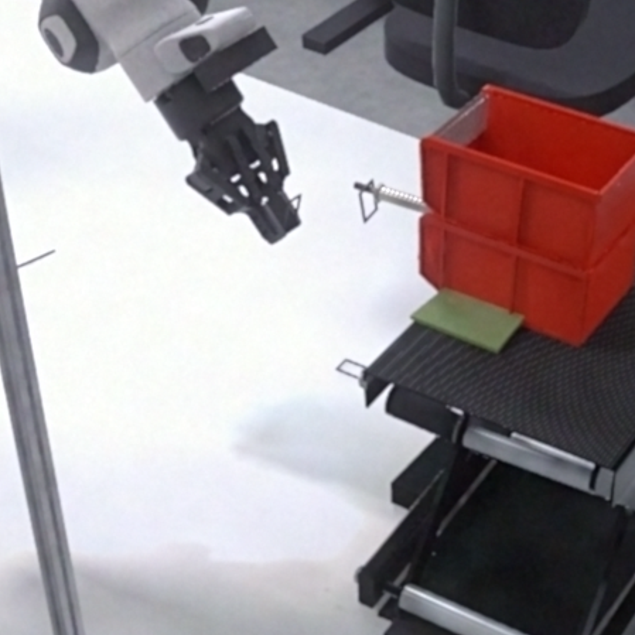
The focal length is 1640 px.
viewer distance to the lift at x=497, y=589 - 5.1 feet
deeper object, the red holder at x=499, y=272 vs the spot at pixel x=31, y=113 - The spot at pixel x=31, y=113
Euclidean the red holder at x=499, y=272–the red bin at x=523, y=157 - 0.4 feet
